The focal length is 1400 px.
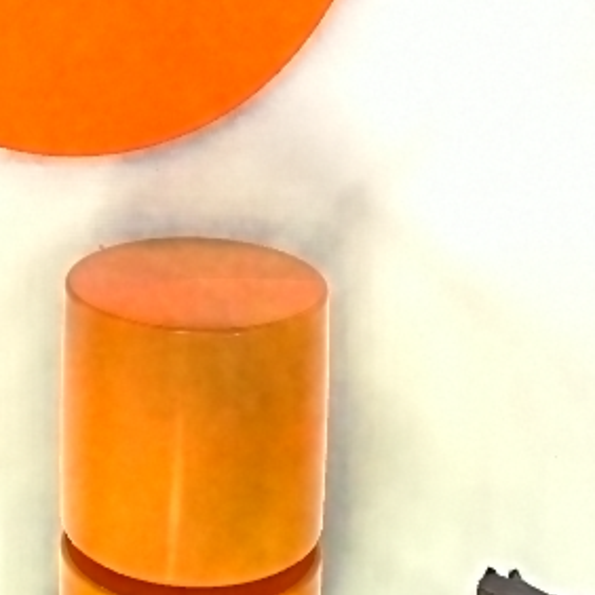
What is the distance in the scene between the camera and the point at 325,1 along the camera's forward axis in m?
0.185

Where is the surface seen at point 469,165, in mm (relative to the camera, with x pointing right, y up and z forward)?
(24, 19, 201)

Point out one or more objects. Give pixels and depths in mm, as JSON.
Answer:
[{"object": "orange cylinder", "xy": [222, 420], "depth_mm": 173}]

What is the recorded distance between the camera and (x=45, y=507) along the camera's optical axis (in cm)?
21.4

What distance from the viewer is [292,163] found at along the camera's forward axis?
0.198 meters

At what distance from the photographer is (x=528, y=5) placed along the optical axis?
0.635 feet

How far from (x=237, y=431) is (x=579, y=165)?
6.6 cm

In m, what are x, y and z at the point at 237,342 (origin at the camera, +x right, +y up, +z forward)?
(-0.007, -0.005, 0.170)

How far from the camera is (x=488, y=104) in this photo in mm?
198

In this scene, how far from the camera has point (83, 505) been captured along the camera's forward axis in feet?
0.602

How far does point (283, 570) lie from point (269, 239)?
0.047 m

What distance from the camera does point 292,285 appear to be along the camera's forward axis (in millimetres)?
183

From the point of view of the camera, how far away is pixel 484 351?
0.212 meters

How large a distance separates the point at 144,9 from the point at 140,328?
0.043 metres
